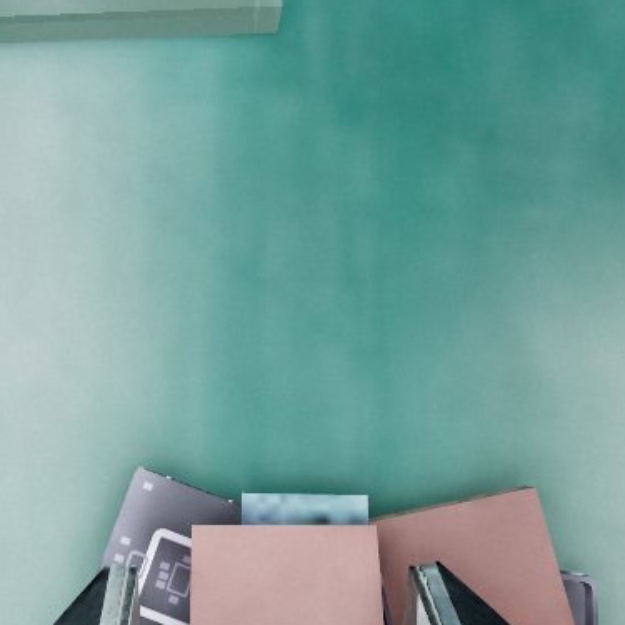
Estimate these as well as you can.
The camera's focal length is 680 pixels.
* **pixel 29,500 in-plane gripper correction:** 5.4 cm to the left; 0.1 cm up
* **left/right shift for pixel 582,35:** 9.5 cm to the right
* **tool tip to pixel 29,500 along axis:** 3.2 cm
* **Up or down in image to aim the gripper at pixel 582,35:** up
